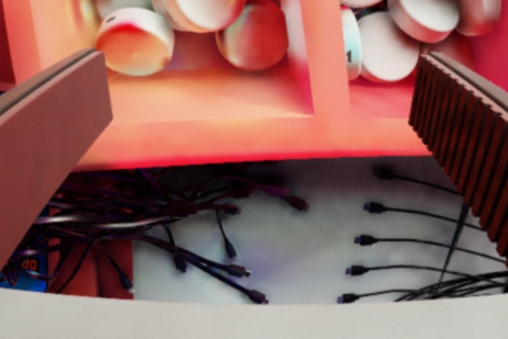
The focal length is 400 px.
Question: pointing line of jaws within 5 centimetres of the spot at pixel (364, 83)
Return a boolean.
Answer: false

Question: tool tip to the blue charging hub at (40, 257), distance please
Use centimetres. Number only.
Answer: 25.0

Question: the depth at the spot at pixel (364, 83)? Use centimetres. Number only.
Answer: 26.5

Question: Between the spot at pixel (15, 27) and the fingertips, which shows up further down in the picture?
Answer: the fingertips

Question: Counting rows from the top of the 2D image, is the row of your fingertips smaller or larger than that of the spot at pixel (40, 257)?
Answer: smaller

